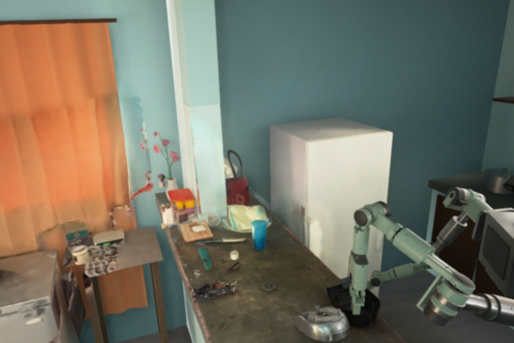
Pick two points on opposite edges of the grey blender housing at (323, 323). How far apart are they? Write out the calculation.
Real size ~ 18.6 cm
Edge pixels: (295, 327), (348, 320)
Apparent size = sqrt((348 - 295)**2 + (327 - 320)**2) = 53 px
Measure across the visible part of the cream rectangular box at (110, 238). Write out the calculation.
Real size ~ 18.1 cm
Edge pixels: (93, 241), (123, 236)
Apparent size = sqrt((123 - 93)**2 + (241 - 236)**2) = 30 px
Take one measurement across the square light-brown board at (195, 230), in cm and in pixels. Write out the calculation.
Real size ~ 15.0 cm
Edge pixels: (182, 233), (210, 228)
Apparent size = sqrt((210 - 182)**2 + (233 - 228)**2) = 28 px
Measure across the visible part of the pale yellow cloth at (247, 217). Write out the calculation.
Real size ~ 20.8 cm
Edge pixels: (229, 217), (267, 217)
Apparent size = 267 - 229 = 38 px
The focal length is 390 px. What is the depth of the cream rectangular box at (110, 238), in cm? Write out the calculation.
Depth = focal length * real size / apparent size = 390 * 18.1 / 30 = 235.3 cm
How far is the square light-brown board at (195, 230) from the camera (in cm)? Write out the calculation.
Depth = focal length * real size / apparent size = 390 * 15.0 / 28 = 208.9 cm
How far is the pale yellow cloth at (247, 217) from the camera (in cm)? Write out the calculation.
Depth = focal length * real size / apparent size = 390 * 20.8 / 38 = 213.5 cm
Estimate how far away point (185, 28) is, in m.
1.915
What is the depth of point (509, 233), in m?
1.423
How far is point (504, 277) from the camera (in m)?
1.446
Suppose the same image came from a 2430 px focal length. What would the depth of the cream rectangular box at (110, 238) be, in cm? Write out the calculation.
Depth = focal length * real size / apparent size = 2430 * 18.1 / 30 = 1466.1 cm
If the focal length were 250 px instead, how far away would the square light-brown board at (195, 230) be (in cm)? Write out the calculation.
Depth = focal length * real size / apparent size = 250 * 15.0 / 28 = 133.9 cm
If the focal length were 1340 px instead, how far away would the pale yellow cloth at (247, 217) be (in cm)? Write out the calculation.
Depth = focal length * real size / apparent size = 1340 * 20.8 / 38 = 733.5 cm
